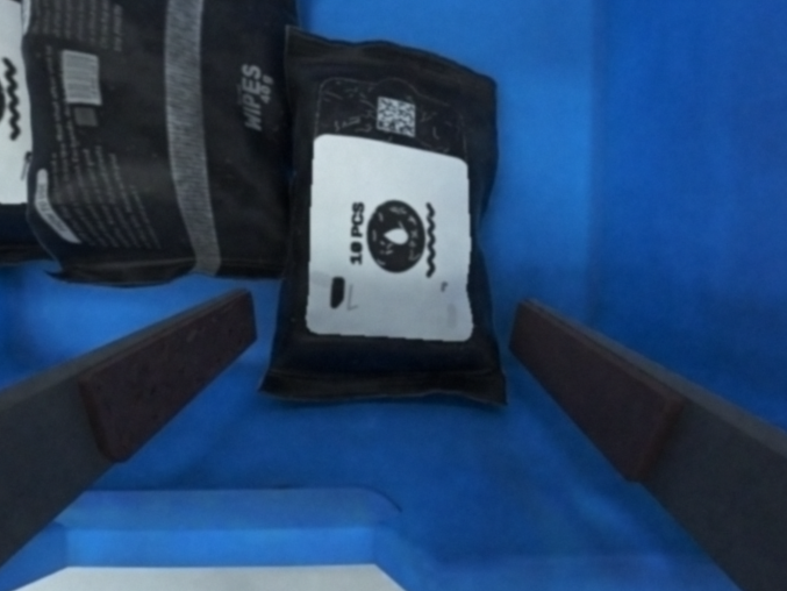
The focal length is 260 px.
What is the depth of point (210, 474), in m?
0.07
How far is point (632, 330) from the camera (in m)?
0.11
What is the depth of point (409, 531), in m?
0.05
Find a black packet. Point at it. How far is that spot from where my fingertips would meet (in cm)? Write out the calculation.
Where the fingertips would meet: at (384, 321), depth ≈ 9.7 cm
Black packet: at (392, 227), depth ≈ 8.6 cm
Forward = object depth − fingertip depth = 8.6 − 9.7 = -1.1 cm
Right of the fingertips ≈ 0.3 cm
Down from the fingertips ≈ -3.1 cm
Straight-line distance = √(forward² + right² + down²) = √((-1.1)² + 0.3² + (-3.1)²) = 3.3 cm
